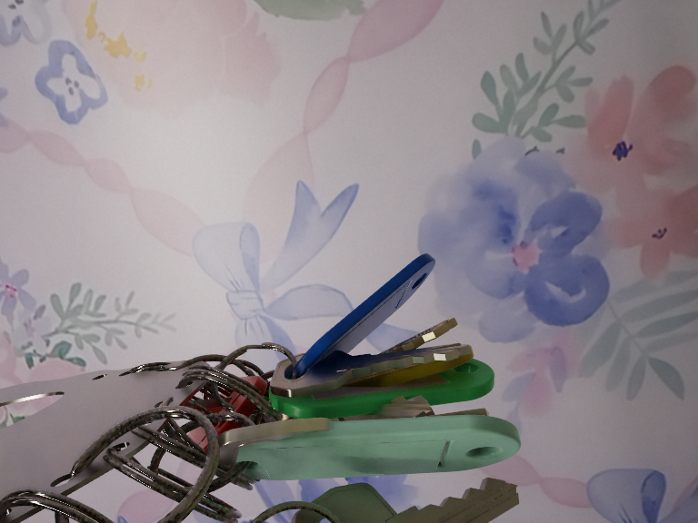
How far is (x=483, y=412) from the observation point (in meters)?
0.103

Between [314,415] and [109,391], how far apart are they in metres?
0.052

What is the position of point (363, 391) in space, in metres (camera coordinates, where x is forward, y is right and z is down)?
(0.121, 0.003, 0.027)

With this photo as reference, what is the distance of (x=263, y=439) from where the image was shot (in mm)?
86

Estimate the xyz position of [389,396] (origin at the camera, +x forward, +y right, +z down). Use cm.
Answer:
(11.7, 0.8, 2.7)

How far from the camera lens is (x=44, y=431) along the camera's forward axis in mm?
115

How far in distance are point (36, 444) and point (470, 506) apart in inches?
3.20

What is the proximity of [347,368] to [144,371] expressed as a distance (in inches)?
2.20

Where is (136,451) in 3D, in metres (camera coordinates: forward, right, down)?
(0.092, -0.034, 0.030)

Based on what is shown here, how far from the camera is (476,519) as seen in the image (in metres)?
0.108

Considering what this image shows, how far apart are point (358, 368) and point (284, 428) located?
3.7 cm

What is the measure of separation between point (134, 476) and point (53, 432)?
40mm

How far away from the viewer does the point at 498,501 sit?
113 mm

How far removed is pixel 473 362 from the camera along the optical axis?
0.134 metres

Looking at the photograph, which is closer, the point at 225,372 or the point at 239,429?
the point at 239,429

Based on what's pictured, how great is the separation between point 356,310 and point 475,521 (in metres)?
0.049

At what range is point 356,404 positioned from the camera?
0.376 ft

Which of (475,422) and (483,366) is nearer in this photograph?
(475,422)

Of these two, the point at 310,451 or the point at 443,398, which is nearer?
the point at 310,451

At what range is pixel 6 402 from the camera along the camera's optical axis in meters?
0.152

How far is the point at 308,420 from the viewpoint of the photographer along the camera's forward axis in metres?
0.087
